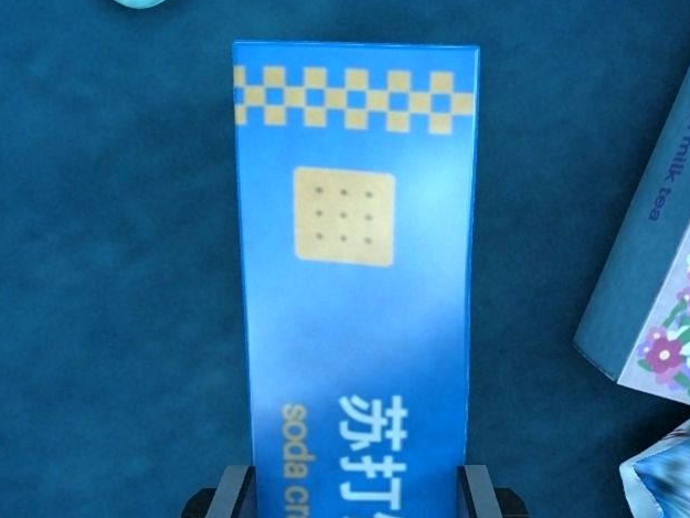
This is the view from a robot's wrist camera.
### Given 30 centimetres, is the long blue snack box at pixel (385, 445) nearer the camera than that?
yes

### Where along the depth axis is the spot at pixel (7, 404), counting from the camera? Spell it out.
twenty-seven centimetres

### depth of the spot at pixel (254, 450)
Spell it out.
sixteen centimetres

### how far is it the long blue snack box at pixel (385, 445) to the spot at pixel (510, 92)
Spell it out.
fifteen centimetres

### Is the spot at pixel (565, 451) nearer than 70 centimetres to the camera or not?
yes

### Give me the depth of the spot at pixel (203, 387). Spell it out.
twenty-eight centimetres

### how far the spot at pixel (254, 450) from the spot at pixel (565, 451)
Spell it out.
eighteen centimetres

